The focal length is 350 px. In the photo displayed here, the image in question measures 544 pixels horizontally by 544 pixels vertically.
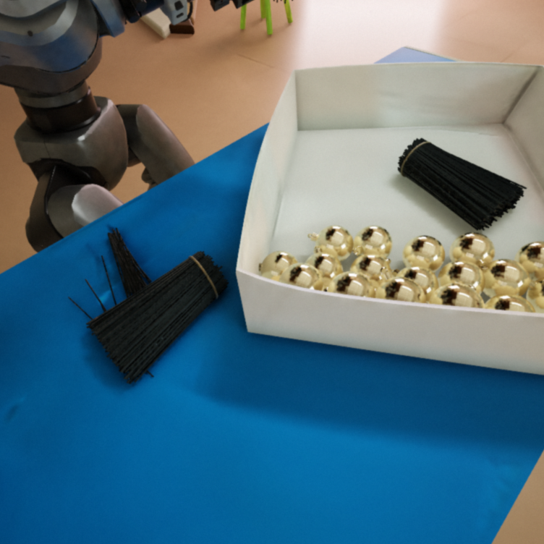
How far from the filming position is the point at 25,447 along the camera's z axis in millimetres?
227

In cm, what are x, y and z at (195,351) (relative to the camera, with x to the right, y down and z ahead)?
(-5.7, 6.0, 26.0)

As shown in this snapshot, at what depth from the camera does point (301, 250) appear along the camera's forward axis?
1.014 feet

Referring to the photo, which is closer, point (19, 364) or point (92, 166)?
point (19, 364)

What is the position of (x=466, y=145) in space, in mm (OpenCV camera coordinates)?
(215, -140, 383)

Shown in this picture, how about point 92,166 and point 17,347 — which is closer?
point 17,347

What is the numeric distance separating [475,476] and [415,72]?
389mm

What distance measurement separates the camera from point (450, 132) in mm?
400

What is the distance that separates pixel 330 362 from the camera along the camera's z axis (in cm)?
24.8

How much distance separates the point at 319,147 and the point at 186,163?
34.4 cm

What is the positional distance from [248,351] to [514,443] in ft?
0.577

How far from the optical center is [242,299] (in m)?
0.230

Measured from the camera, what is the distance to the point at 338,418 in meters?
0.225

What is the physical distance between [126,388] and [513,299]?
0.272m

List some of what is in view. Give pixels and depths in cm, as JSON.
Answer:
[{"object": "gold ball", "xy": [328, 237], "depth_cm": 27.6}]

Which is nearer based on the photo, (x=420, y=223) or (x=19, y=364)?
(x=19, y=364)

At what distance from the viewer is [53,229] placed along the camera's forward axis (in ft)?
1.419

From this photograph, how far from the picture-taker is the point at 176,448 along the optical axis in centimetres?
22.0
